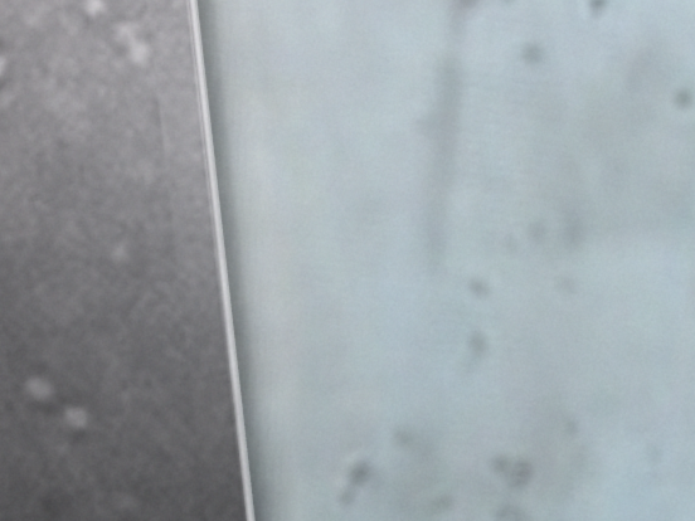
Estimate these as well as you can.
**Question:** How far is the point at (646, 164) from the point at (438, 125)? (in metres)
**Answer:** 0.02 m

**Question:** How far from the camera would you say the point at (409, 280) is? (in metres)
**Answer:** 0.12 m

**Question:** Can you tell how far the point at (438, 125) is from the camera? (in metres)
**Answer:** 0.12 m

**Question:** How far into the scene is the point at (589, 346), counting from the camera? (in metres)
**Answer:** 0.12 m

